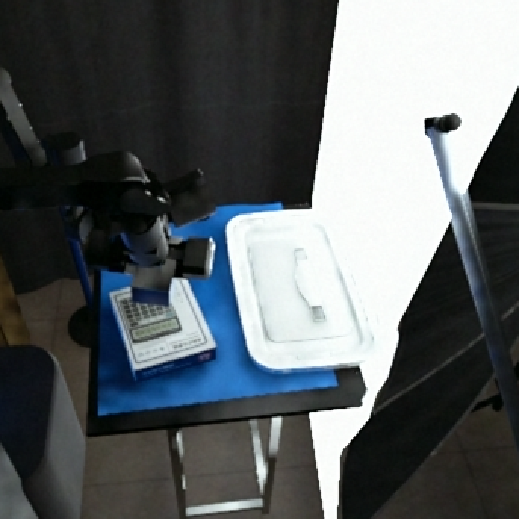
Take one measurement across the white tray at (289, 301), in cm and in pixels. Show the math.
Physical size ≈ 23.7 cm
Edge pixels: (237, 301), (361, 279)
Apparent size = sqrt((361 - 237)^2 + (301 - 279)^2) = 126 px
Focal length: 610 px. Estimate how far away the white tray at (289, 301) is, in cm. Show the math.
Distance = focal length * physical size / apparent size = 610 * 23.7 / 126 = 114.7 cm
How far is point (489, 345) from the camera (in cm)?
77.3
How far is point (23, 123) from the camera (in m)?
1.029
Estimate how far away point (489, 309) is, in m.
0.756
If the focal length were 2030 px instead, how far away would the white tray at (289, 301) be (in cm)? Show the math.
Distance = focal length * physical size / apparent size = 2030 * 23.7 / 126 = 381.8 cm
